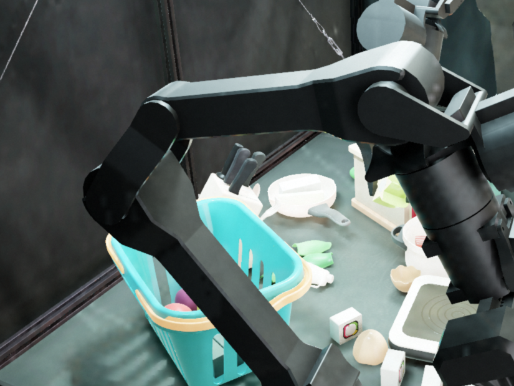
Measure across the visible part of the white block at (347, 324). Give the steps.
Physical size: about 4.5 cm
Edge pixels: (330, 333), (361, 317)
Size in the image = sqrt((361 - 330)^2 + (333 - 317)^2) = 35 px
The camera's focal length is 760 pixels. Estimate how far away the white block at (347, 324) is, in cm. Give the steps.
Distance = focal length * physical size / size in the image = 760 * 4.5 / 35 = 97.7 cm
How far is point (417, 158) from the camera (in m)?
0.523
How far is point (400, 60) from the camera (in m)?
0.506
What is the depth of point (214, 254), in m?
0.654
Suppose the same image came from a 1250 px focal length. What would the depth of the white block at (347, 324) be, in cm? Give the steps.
Distance = focal length * physical size / size in the image = 1250 * 4.5 / 35 = 160.7 cm
